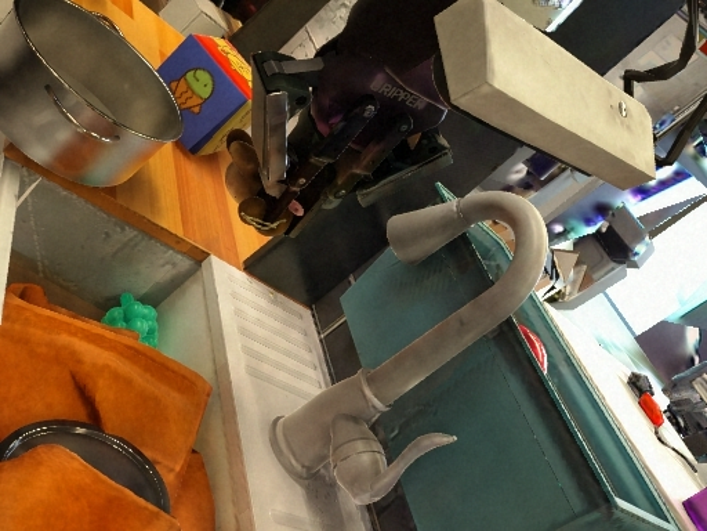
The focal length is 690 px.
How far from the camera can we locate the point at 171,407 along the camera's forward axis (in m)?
0.425

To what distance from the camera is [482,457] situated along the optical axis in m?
0.402

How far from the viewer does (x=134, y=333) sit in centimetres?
45.6

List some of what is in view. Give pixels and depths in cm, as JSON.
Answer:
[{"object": "silver pot", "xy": [71, 56], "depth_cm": 51.1}, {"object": "faucet spout", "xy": [478, 317], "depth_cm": 40.1}, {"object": "faucet lever", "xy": [352, 444], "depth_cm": 41.0}, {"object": "brown toy", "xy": [239, 190], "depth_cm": 40.1}]

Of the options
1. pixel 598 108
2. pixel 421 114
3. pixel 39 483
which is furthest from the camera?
pixel 421 114

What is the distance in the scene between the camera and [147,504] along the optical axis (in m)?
0.359

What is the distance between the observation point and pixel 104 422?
1.326 ft

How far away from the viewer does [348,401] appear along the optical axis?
0.429m

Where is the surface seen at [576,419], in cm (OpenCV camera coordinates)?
(14.9, 10.3, 46.2)

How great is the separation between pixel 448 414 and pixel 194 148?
34.1cm

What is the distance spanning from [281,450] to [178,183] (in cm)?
24.9

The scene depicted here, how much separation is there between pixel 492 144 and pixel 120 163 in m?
0.277

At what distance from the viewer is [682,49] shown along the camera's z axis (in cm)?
27.9

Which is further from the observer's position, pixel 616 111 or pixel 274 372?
pixel 274 372

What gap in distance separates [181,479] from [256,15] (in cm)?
54.3

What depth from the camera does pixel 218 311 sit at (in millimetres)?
500

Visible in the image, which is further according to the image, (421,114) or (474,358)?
(474,358)

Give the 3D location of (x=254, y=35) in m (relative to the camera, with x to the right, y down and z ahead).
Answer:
(-0.112, -0.261, 0.785)
